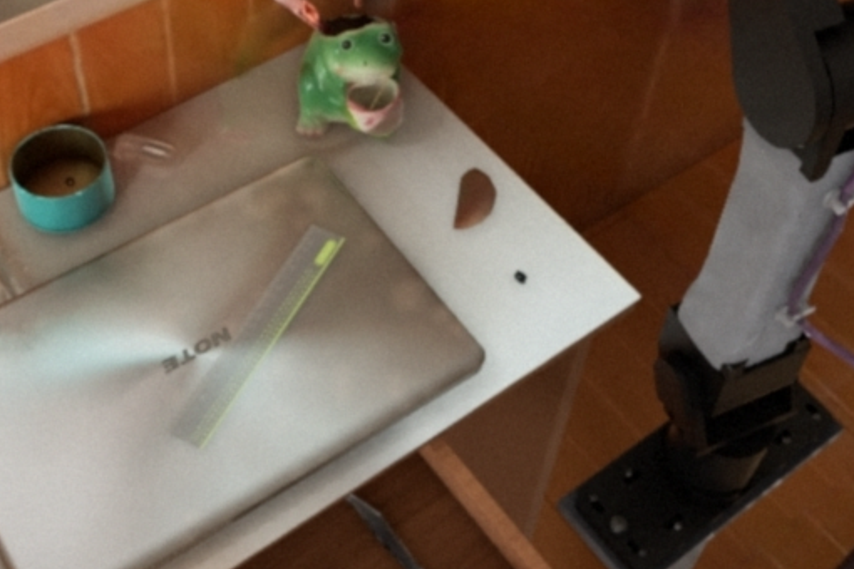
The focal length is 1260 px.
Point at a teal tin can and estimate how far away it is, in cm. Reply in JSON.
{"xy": [32, 163], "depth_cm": 105.2}
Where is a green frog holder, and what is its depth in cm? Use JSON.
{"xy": [339, 84], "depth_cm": 107.7}
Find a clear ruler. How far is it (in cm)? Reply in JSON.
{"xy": [267, 322], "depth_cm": 94.7}
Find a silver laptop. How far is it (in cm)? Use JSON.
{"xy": [141, 333], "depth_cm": 93.8}
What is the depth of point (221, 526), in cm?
85.1
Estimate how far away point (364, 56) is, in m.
1.04
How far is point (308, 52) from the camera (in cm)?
109.4
